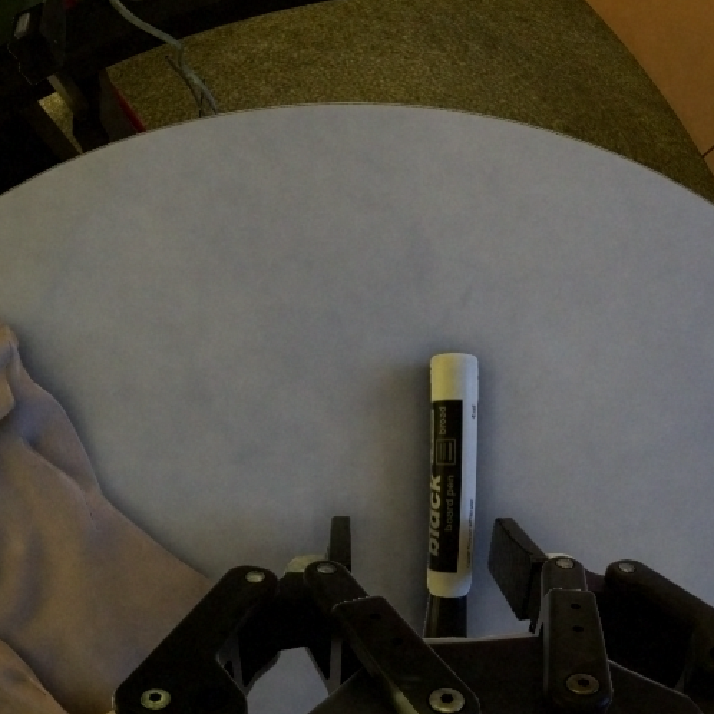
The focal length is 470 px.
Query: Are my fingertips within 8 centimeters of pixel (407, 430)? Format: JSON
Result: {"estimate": true}
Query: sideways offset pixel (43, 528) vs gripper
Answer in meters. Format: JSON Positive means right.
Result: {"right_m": -0.163}
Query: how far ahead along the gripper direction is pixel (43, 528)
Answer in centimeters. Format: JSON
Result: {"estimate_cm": 0.9}
